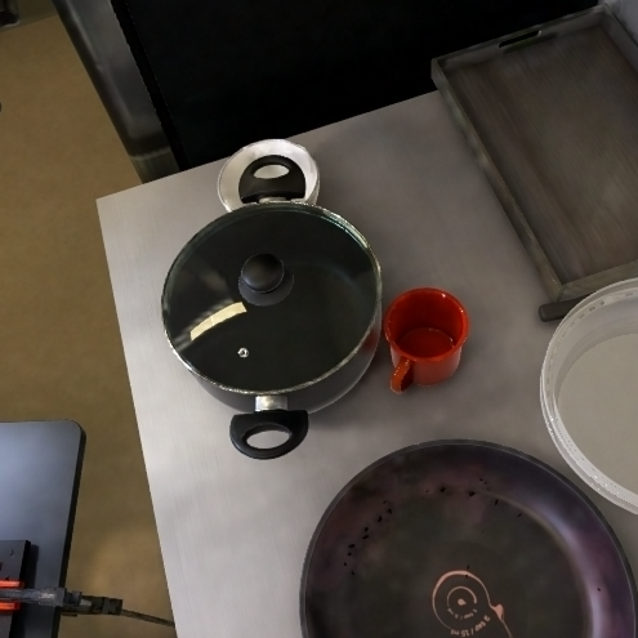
[request] Is the dark tray at [554, 145] or is the glass pot lid at [259, 275] the farther one from the camera? Format: JSON
[reply] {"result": "dark tray"}
[request] Is the red mug at [432, 326] or is the black pot at [272, 416] the farther one from the camera? Format: JSON
[reply] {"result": "red mug"}
[request] Is pixel [119, 103] or is pixel [5, 551] the farther one from the camera? Format: JSON
[reply] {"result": "pixel [119, 103]"}
[request] Is pixel [259, 526] or is pixel [164, 223] the farther one from the camera? Format: JSON
[reply] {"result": "pixel [164, 223]"}
[request] Is pixel [540, 429] or is pixel [400, 81] the farther one from the camera? Format: JSON
[reply] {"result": "pixel [400, 81]"}
[request] What's the depth to pixel [76, 435], in cm? Round it. Format: JSON
[reply] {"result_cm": 85}
[request] The red mug at [432, 326] and the black pot at [272, 416]: distance, in cm? Round it. Format: JSON
[reply] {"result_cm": 25}
